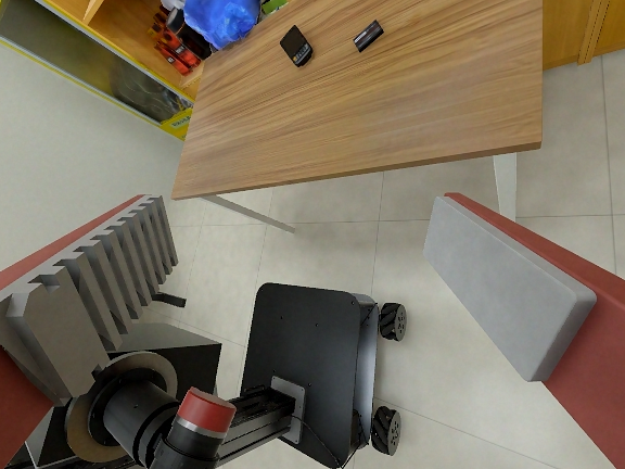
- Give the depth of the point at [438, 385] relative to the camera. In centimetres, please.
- 106.3 cm
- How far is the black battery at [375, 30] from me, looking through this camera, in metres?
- 0.678 m
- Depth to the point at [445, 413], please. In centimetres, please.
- 103.1 cm
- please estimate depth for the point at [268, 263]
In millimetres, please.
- 1754 mm
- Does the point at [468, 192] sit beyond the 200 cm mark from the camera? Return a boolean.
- False
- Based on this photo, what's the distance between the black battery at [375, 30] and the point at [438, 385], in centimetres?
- 120.7 cm
